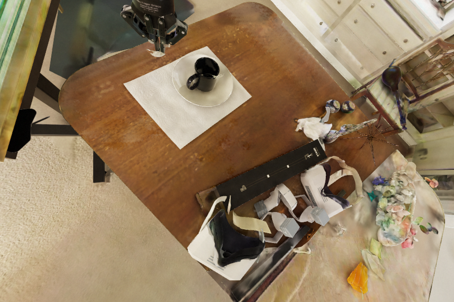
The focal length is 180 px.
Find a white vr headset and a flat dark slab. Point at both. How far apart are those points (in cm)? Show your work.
White vr headset: pixel (319, 189), depth ≈ 62.8 cm
Flat dark slab: pixel (250, 286), depth ≈ 53.4 cm
Offset across the image ≈ 35.8 cm
Depth offset = 62.8 - 53.4 = 9.4 cm
Distance = √(offset across the image² + depth offset²) = √(35.8² + 9.4²) = 37.0 cm
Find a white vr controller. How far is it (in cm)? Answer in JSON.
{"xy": [290, 230], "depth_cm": 51.1}
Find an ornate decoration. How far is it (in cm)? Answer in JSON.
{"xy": [328, 137], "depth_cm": 78.4}
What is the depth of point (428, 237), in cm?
87.1
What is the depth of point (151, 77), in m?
0.621
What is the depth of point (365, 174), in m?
0.845
